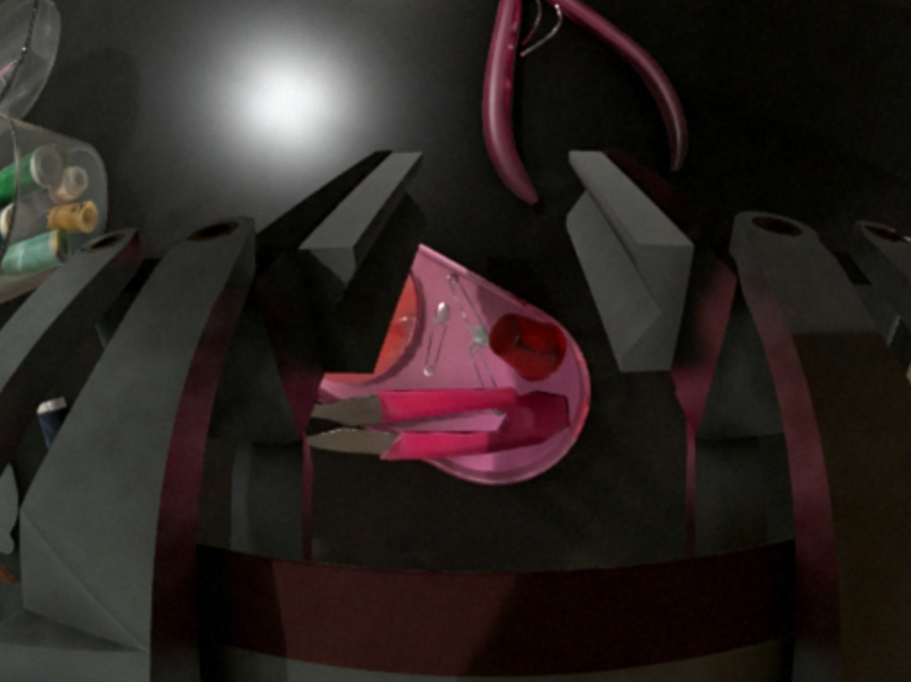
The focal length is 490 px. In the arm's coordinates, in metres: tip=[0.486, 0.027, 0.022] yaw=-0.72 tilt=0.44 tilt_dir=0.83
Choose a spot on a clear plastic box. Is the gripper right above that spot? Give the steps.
Clear plastic box: at (18, 72)
Going straight down, the gripper lands at: (495, 214)
Gap right in the picture ≈ -0.184 m
Gap up in the picture ≈ 0.065 m
Picture right, in the arm's axes = (cos(yaw), sin(yaw)) = (cos(-0.72), sin(-0.72)) = (0.752, -0.659)
Picture up, in the arm's axes = (-sin(yaw), cos(yaw)) = (0.659, 0.752)
Move = gap right * picture right + gap up * picture up = -0.184 * (0.752, -0.659) + 0.065 * (0.659, 0.752) = (-0.096, 0.170) m
Goal = tip + move = (0.486, 0.027) + (-0.096, 0.170) = (0.390, 0.197) m
Distance to move = sqrt((-0.096)^2 + 0.170^2) = 0.195 m
Lined up (within 0.02 m)? 0.195 >= 0.02, so no
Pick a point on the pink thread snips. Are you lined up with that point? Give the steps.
Pink thread snips: at (535, 408)
Going straight down, the gripper lands at: (495, 214)
Gap right in the picture ≈ 0.013 m
Gap up in the picture ≈ -0.067 m
Picture right, in the arm's axes = (cos(yaw), sin(yaw)) = (cos(-0.72), sin(-0.72)) = (0.752, -0.659)
Picture up, in the arm's axes = (-sin(yaw), cos(yaw)) = (0.659, 0.752)
Move = gap right * picture right + gap up * picture up = 0.013 * (0.752, -0.659) + (-0.067) * (0.659, 0.752) = (-0.034, -0.059) m
Goal = tip + move = (0.486, 0.027) + (-0.034, -0.059) = (0.452, -0.032) m
Distance to move = sqrt((-0.034)^2 + (-0.059)^2) = 0.068 m
Lined up (within 0.02 m)? 0.068 >= 0.02, so no
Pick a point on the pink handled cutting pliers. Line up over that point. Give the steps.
Pink handled cutting pliers: at (505, 45)
Going straight down, the gripper lands at: (495, 214)
Gap right in the picture ≈ 0.004 m
Gap up in the picture ≈ 0.059 m
Picture right, in the arm's axes = (cos(yaw), sin(yaw)) = (cos(-0.72), sin(-0.72)) = (0.752, -0.659)
Picture up, in the arm's axes = (-sin(yaw), cos(yaw)) = (0.659, 0.752)
Move = gap right * picture right + gap up * picture up = 0.004 * (0.752, -0.659) + 0.059 * (0.659, 0.752) = (0.042, 0.042) m
Goal = tip + move = (0.486, 0.027) + (0.042, 0.042) = (0.528, 0.069) m
Distance to move = sqrt(0.042^2 + 0.042^2) = 0.059 m
Lined up before the move (within 0.02 m)? 0.059 >= 0.02, so no
